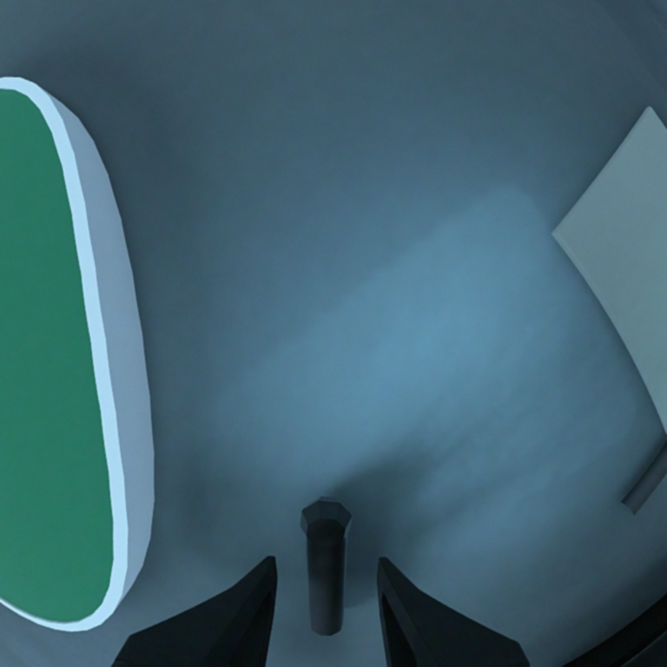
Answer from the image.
Prompt: What's the left/right, up/down, in/out move that gets the jaws onto pixel (x=114, y=222)?
Options: left: 83 millimetres, down: 136 millimetres, forward: 6 millimetres | right: 83 millimetres, up: 136 millimetres, forward: 6 millimetres | right: 83 millimetres, down: 136 millimetres, forward: 6 millimetres | left: 83 millimetres, up: 136 millimetres, forward: 6 millimetres
Response: left: 83 millimetres, up: 136 millimetres, forward: 6 millimetres

Prompt: How far should I advance the hand so its fingertips are level with pixel (x=662, y=386) in millimeters?
Response: 8 millimetres

Prompt: I need to point straight at pixel (x=80, y=126). How much left/right, how much up/down?
Options: left: 115 millimetres, up: 190 millimetres | right: 115 millimetres, up: 190 millimetres | right: 115 millimetres, down: 190 millimetres | left: 115 millimetres, down: 190 millimetres
Response: left: 115 millimetres, up: 190 millimetres

Prompt: Should the gripper go up or down in the onboard camera view so it's aimed squarely at pixel (x=662, y=386)?
Options: up | down
Response: up

Prompt: How far must the jaws travel forward to reach the level of pixel (x=80, y=126) in millimeters?
Response: 6 millimetres

Prompt: Gripper needs to go left or right to reach pixel (x=662, y=386)?
Options: left | right
Response: right

